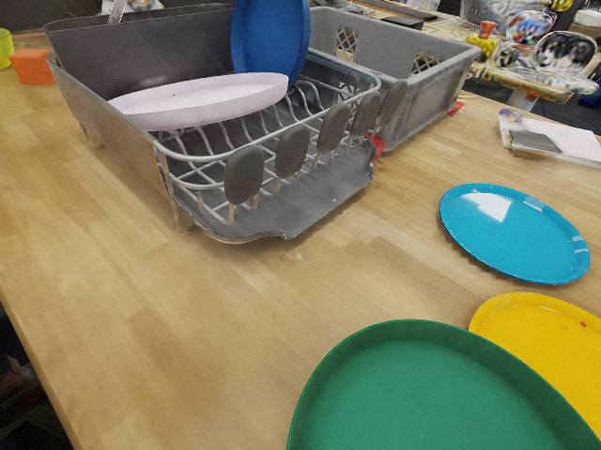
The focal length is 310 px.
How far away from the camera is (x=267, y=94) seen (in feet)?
1.179

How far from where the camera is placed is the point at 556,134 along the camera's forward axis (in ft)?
1.900

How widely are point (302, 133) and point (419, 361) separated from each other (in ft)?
0.690

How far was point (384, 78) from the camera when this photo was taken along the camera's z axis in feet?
1.436

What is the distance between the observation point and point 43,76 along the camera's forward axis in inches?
23.74

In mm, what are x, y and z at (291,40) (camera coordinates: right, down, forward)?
(-13, -272, 459)

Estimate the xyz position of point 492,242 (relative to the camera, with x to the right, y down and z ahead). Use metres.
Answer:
(0.238, 0.022, 0.386)

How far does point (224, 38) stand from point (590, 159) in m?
0.655

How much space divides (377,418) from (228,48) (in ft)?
1.932

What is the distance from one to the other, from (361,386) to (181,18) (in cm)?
53.9

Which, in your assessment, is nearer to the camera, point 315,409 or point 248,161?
point 315,409

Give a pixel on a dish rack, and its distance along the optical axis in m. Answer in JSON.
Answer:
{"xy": [233, 188], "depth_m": 0.259}

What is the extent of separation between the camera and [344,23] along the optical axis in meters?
0.734

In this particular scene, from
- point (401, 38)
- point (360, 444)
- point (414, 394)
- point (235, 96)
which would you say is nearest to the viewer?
point (360, 444)

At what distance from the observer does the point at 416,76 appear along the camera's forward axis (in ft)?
1.479

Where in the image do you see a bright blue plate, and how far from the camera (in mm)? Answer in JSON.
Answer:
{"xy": [487, 232], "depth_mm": 397}

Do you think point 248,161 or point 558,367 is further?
point 558,367

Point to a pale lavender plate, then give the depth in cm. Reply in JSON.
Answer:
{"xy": [185, 112], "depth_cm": 32.0}

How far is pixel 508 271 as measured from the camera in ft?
1.163

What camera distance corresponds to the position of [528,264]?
364 millimetres
